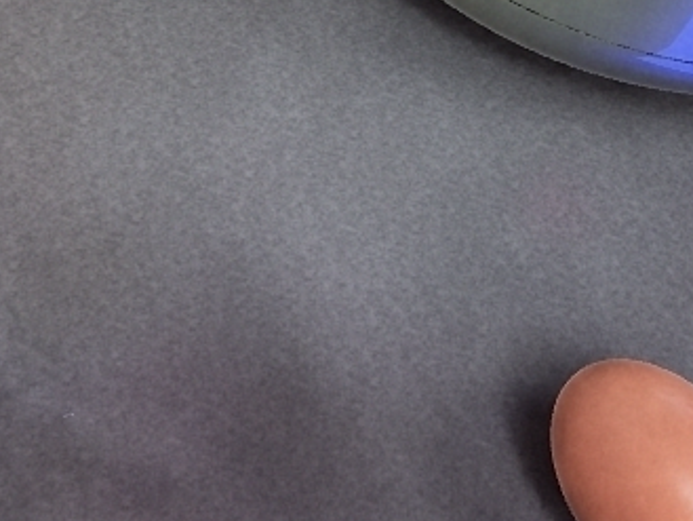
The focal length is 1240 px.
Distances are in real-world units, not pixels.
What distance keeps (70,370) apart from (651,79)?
176 mm

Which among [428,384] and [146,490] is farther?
[428,384]

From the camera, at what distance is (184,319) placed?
313 millimetres

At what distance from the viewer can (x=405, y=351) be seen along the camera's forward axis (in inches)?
12.58

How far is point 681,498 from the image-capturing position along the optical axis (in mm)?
269

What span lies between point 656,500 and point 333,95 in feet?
0.483

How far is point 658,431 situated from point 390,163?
0.366 feet

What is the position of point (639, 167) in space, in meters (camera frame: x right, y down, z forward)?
(0.085, -0.027, 0.362)

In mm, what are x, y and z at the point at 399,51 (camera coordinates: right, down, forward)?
(16, -62, 367)

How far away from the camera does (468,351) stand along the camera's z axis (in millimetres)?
323

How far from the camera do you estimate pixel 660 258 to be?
1.140ft

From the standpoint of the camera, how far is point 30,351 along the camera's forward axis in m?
0.301

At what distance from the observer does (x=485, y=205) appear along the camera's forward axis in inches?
13.61

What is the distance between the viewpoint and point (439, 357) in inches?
12.61

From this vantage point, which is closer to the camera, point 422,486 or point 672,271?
point 422,486

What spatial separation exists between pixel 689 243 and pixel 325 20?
12.4 cm

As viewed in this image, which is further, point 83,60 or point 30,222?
point 83,60
